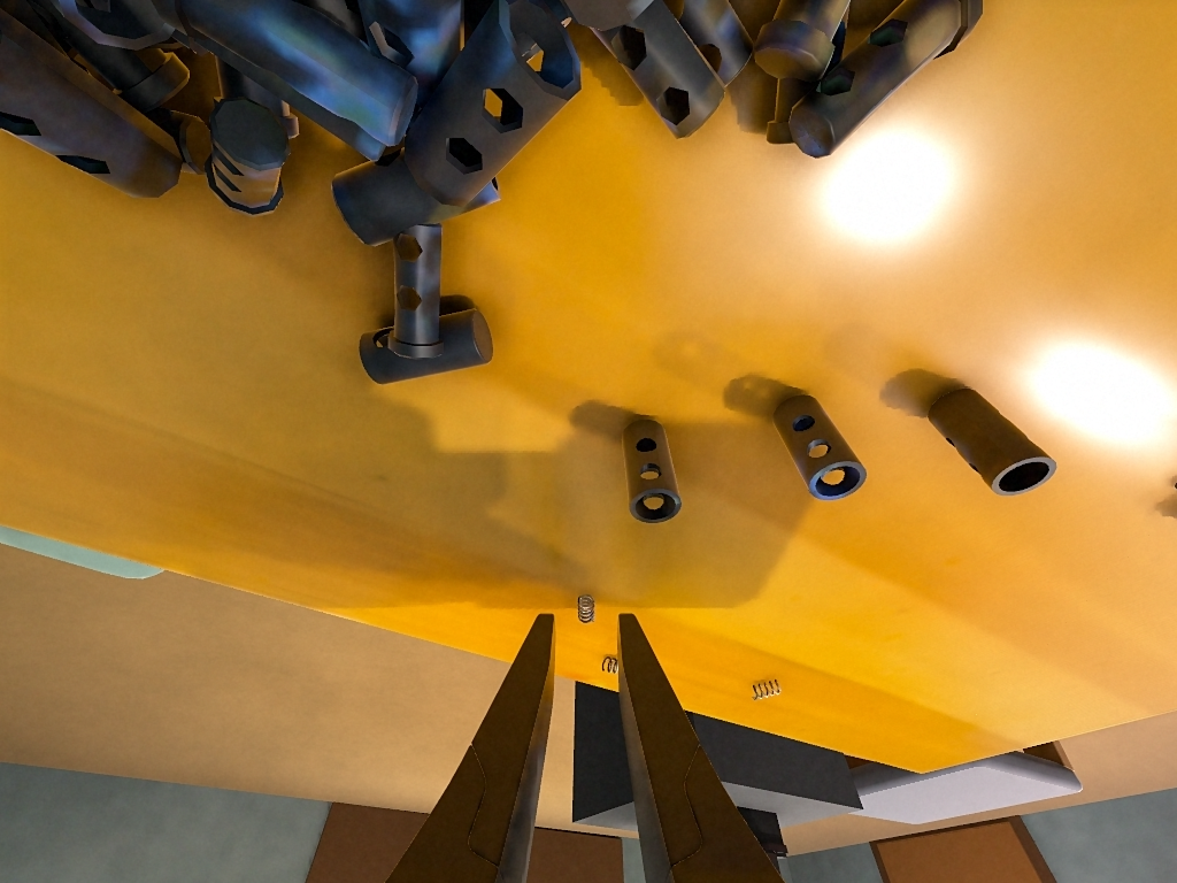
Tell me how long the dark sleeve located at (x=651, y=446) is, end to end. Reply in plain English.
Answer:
It measures roughly 1.9 centimetres.
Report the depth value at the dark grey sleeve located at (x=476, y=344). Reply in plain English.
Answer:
Close to 6.7 centimetres.
